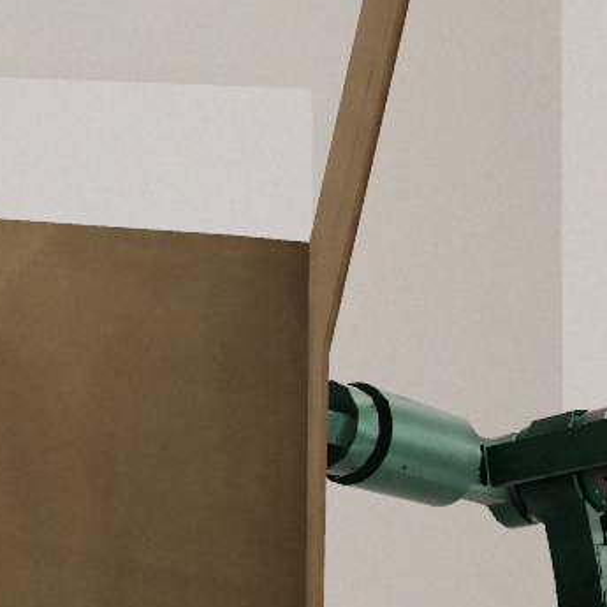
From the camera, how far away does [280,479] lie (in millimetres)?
145

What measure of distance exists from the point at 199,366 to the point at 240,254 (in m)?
0.016

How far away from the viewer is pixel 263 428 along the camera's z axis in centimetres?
14.4

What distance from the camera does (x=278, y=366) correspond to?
0.142 meters

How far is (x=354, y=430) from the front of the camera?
61.8 centimetres

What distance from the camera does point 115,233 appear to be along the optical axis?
14.6 centimetres

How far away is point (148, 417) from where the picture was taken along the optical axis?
149mm

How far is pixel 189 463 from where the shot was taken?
149mm

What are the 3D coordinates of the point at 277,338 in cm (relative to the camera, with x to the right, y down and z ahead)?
(-0.3, 0.4, 14.1)

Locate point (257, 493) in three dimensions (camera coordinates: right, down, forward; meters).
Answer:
(-0.006, 0.025, 0.146)

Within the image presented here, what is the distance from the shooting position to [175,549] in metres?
0.152

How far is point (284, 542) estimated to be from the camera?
0.480 feet

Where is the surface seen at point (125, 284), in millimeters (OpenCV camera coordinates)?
(-23, -2, 147)

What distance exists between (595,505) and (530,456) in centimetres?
5.2
